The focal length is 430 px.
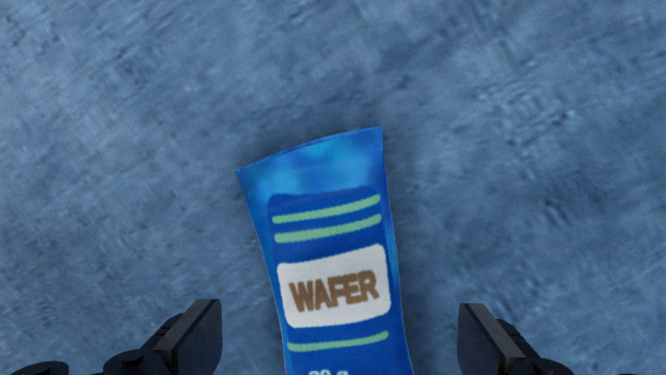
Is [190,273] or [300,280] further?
[190,273]

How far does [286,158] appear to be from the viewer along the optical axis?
17.7 cm

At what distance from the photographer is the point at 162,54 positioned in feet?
0.634

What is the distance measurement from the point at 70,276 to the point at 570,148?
0.793ft

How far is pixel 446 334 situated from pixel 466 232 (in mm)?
50

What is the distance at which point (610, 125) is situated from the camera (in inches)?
7.37

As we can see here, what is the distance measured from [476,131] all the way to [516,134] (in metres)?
0.018

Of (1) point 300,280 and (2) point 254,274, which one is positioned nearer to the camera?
(1) point 300,280

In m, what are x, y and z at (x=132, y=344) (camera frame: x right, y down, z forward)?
(-0.100, 0.078, 0.215)

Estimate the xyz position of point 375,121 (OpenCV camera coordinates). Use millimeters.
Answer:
(19, -29, 192)

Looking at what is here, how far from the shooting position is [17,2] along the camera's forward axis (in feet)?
0.635

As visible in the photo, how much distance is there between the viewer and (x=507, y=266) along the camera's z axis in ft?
0.652

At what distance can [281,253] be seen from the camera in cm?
17.9

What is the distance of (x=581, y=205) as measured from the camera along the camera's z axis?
19.3 centimetres

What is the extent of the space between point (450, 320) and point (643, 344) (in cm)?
8.9

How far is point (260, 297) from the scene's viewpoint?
20.8cm
